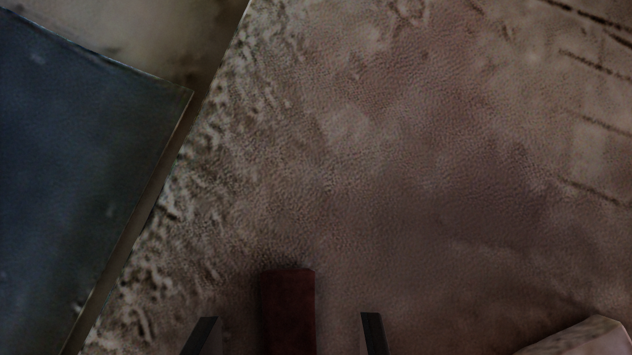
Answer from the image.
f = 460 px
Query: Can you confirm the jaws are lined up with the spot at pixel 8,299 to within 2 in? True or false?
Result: False.
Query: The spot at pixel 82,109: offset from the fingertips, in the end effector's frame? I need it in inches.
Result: 3.7 in to the left / 3.1 in up / 2.0 in forward.
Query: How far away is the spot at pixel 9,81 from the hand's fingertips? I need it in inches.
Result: 6.5 in.
